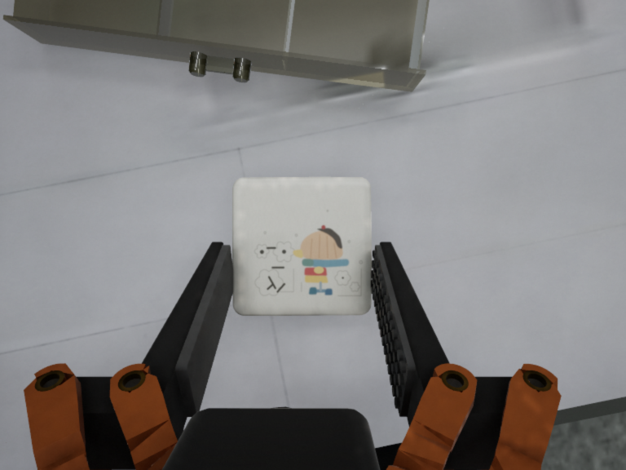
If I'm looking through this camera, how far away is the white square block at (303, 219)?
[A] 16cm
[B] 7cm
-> [A]
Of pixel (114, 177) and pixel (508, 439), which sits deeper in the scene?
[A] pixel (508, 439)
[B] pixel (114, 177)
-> [B]
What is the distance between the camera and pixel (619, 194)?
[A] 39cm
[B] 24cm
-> [B]
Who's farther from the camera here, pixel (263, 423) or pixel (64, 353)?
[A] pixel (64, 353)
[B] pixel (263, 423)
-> [A]
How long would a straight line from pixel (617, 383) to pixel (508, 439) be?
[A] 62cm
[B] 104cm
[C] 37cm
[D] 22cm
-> [D]
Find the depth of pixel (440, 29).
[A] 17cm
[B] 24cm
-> [B]
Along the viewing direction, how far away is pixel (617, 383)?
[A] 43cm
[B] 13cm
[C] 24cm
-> [C]
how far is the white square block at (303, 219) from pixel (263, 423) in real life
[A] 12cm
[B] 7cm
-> [A]
